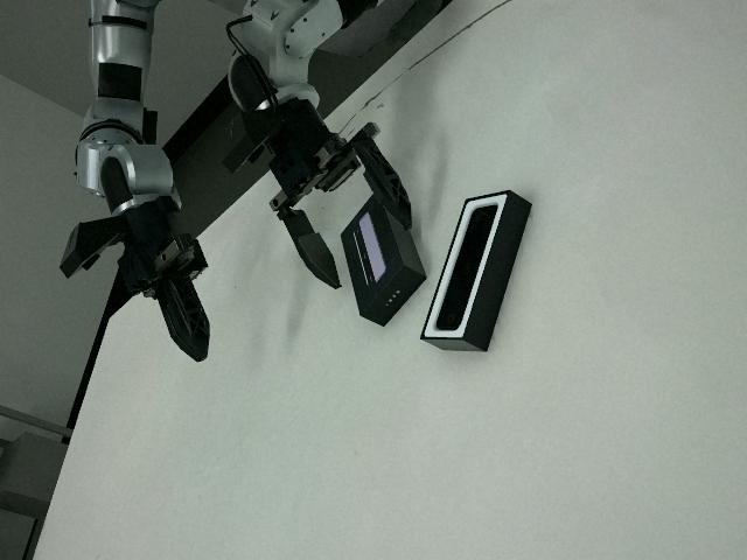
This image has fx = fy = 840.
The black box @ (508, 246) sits 0.532 metres from the camera.
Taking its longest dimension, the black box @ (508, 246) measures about 0.109 metres.
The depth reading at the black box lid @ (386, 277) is 0.613 metres.
